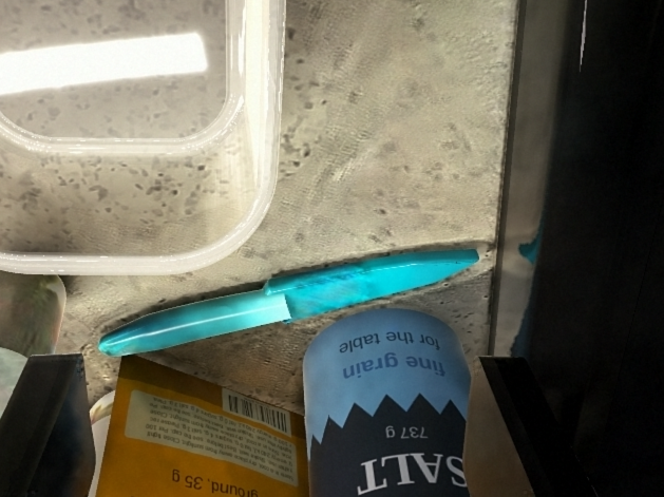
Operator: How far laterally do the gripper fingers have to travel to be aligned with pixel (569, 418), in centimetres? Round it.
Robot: About 13 cm right, I think.
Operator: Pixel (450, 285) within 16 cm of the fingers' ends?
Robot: Nope.
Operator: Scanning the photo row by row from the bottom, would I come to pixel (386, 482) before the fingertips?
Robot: Yep.
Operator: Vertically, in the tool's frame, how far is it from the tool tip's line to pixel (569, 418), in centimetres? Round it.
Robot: About 15 cm down.
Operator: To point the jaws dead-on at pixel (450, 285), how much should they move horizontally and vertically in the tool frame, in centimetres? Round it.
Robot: It's 9 cm right and 11 cm down in the gripper's frame.
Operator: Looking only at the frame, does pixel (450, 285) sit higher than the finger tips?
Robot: Yep.
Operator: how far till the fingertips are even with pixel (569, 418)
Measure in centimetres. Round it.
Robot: Approx. 17 cm.
